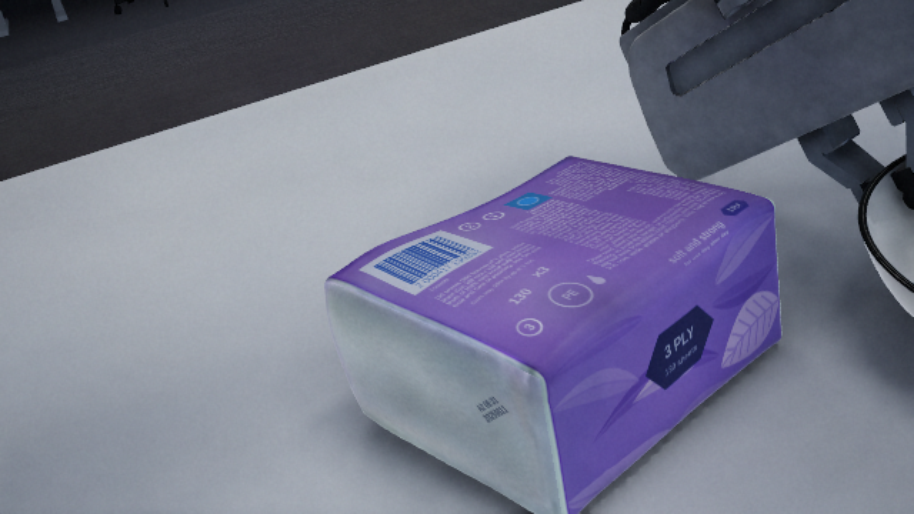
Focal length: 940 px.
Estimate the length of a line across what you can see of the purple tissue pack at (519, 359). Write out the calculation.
True size ~ 15.6 cm
Edges: (379, 425), (776, 239)
Size in pixels = sqrt((776 - 379)**2 + (425 - 239)**2) = 438 px
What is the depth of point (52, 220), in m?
0.638
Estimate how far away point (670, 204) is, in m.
0.332
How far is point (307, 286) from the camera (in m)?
0.477
